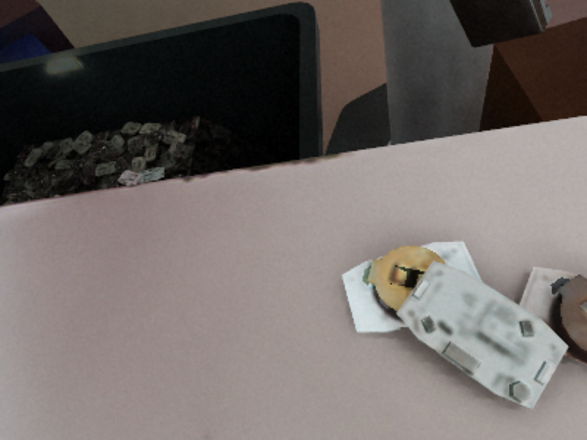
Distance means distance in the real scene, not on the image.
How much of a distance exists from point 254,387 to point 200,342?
1.9 cm

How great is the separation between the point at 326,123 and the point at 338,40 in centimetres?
35.2

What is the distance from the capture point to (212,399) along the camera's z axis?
101 millimetres

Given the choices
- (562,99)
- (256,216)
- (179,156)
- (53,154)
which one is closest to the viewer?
(256,216)

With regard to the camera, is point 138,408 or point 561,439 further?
point 138,408

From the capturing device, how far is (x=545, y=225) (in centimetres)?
10.2

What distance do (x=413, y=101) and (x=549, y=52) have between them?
0.362m

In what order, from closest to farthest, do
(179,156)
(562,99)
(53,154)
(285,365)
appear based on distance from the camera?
(285,365) → (562,99) → (179,156) → (53,154)

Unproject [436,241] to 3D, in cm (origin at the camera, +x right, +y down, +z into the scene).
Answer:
(3.6, 0.5, 10.7)

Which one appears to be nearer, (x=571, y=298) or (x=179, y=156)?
(x=571, y=298)

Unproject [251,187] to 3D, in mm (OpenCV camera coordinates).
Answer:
(-13, -10, 131)

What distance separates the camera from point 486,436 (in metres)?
0.083

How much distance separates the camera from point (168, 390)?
0.104m

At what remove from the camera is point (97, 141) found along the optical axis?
1.858 feet

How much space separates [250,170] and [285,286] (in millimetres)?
42

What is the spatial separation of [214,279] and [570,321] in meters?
0.084

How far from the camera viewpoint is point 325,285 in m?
0.108

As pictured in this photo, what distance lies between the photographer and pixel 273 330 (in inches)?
4.15

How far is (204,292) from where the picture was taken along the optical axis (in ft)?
0.380

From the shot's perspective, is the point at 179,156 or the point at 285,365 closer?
the point at 285,365

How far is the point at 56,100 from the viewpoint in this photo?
22.20 inches

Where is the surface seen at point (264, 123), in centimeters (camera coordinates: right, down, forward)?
(-3.8, -13.0, 58.2)

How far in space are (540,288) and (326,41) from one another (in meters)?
1.383
